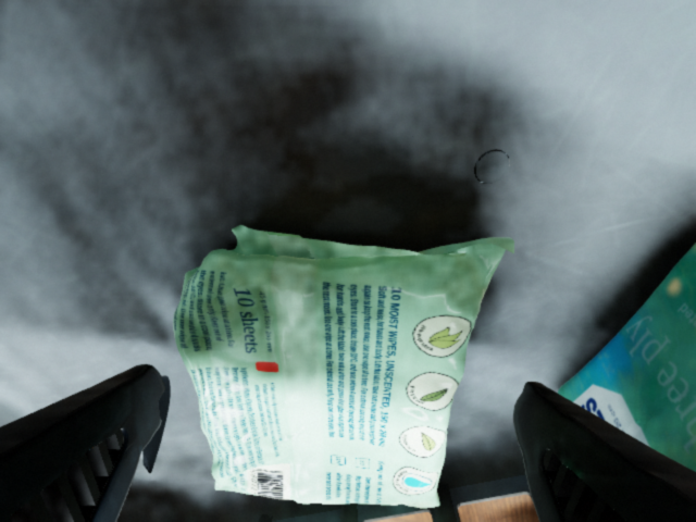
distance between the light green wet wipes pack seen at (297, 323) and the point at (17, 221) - 7.1 centimetres
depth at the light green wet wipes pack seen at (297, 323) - 8.1 centimetres
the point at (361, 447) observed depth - 10.6 centimetres
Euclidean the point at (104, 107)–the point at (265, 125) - 3.2 centimetres
